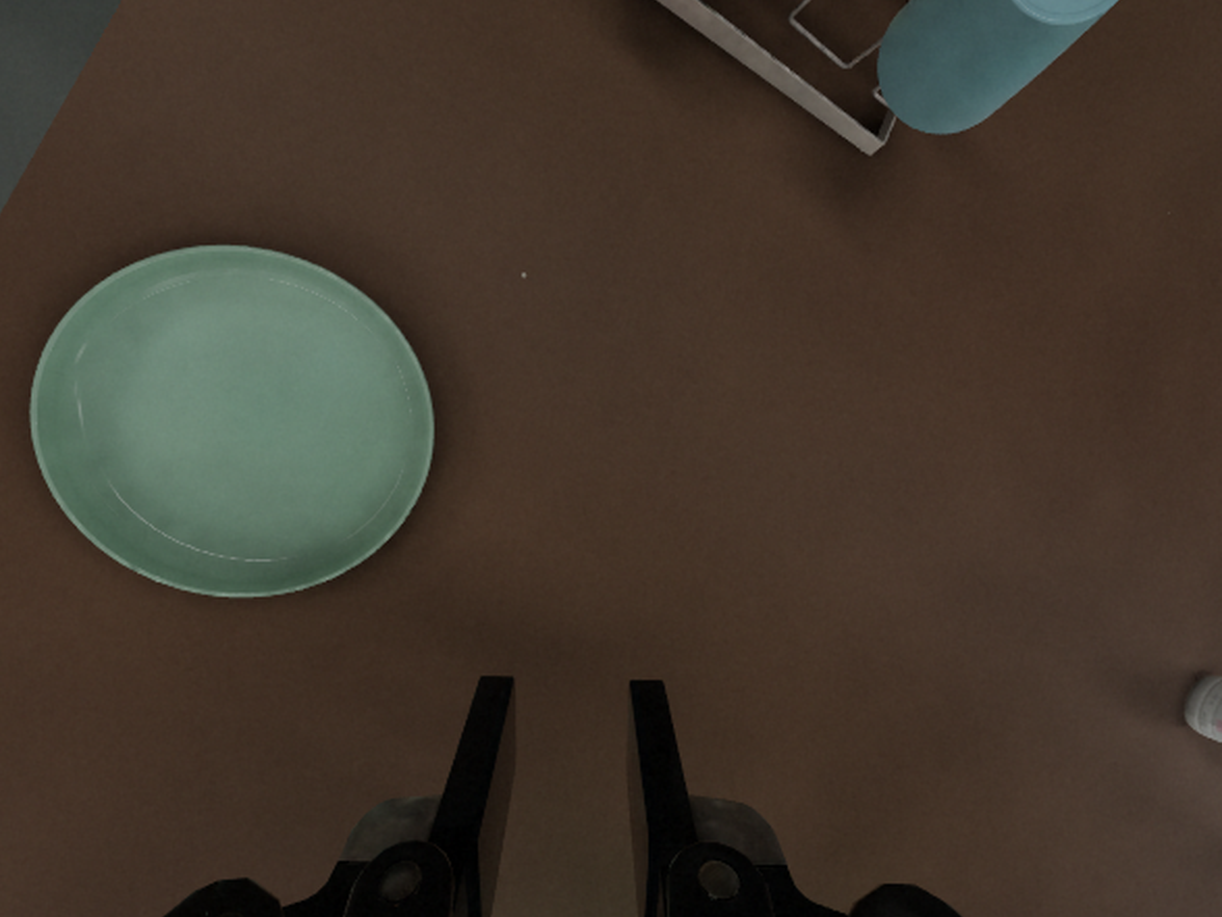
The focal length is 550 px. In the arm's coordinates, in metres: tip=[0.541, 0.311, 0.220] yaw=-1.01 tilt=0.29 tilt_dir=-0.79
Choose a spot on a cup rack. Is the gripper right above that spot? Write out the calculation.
Cup rack: at (684, 7)
Going straight down, the gripper lands at: (473, 477)
Gap right in the picture ≈ 0.131 m
Gap up in the picture ≈ 0.279 m
Picture right, in the arm's axes = (cos(yaw), sin(yaw)) = (cos(-1.01), sin(-1.01)) = (0.532, -0.847)
Picture up, in the arm's axes = (-sin(yaw), cos(yaw)) = (0.847, 0.532)
Move = gap right × picture right + gap up × picture up = 0.131 × (0.532, -0.847) + 0.279 × (0.847, 0.532) = (0.306, 0.037) m
Target = tip + move = (0.541, 0.311) + (0.306, 0.037) = (0.847, 0.348) m
Distance to move = √(0.306² + 0.037²) = 0.308 m
Lined up (within 0.02 m)? 0.308 ≥ 0.02, so no
